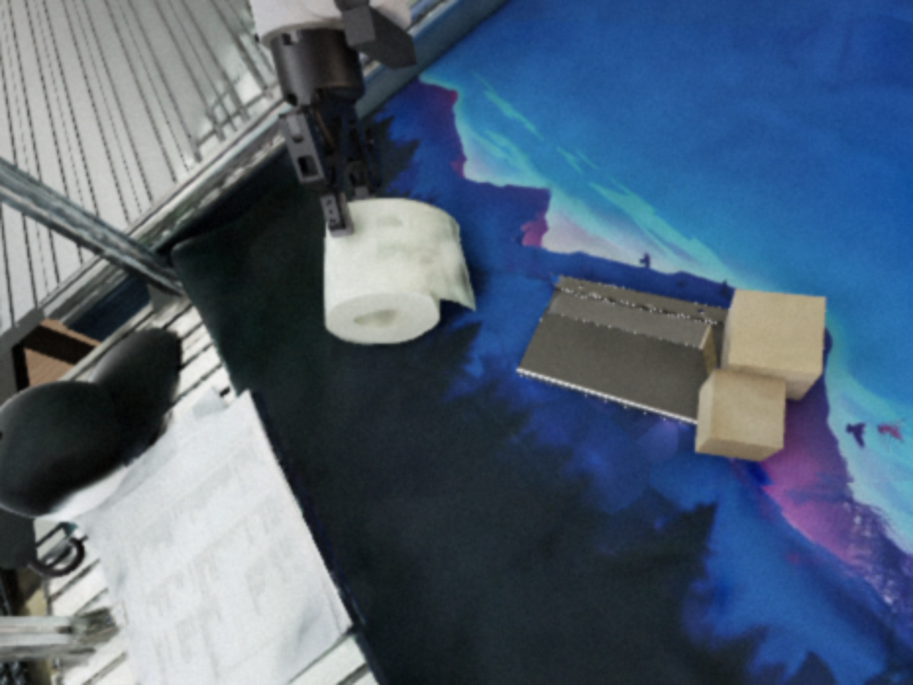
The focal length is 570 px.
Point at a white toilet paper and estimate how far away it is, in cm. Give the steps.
Position in the image: (387, 262)
Edge pixels: (323, 270), (467, 270)
Apparent size = 467 − 323 = 144 px
True size ≈ 13.5 cm
Depth = focal length × true size / apparent size = 570 × 13.5 / 144 = 53.4 cm
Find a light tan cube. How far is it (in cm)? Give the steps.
Position in the image: (756, 428)
Edge pixels: (738, 457), (745, 372)
Apparent size = √((745 − 738)² + (457 − 372)²) = 85 px
True size ≈ 6.3 cm
Depth = focal length × true size / apparent size = 570 × 6.3 / 85 = 42.2 cm
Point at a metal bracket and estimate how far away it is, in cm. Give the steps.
Position in the image: (637, 338)
Edge pixels: (608, 402), (641, 292)
Apparent size = √((641 − 608)² + (402 − 292)²) = 115 px
True size ≈ 10.0 cm
Depth = focal length × true size / apparent size = 570 × 10.0 / 115 = 49.6 cm
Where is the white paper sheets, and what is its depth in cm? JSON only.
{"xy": [222, 491], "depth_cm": 60.4}
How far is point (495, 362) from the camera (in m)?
0.548
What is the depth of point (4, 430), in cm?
60.8
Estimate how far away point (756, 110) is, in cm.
54.4
